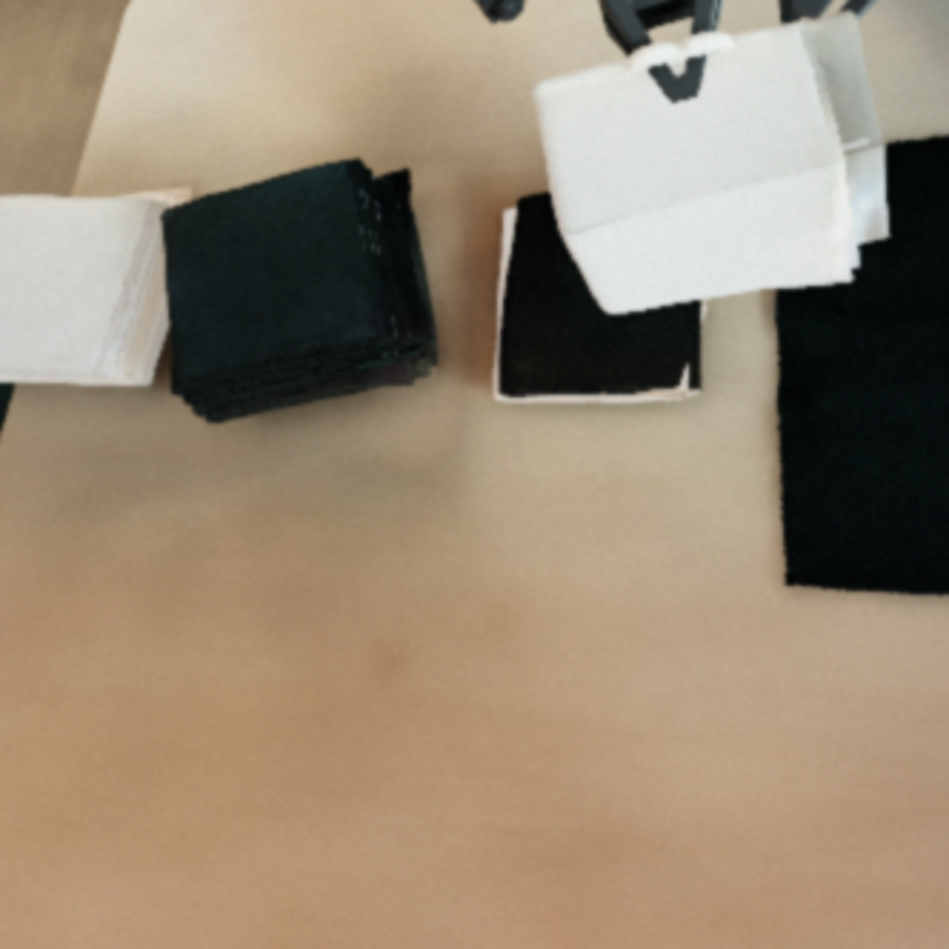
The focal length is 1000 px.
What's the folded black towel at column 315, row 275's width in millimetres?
Best guess: 148 millimeters.
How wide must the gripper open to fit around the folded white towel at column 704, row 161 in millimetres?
My estimate is 172 millimeters.
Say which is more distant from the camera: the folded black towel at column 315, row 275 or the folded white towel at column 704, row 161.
The folded black towel is more distant.
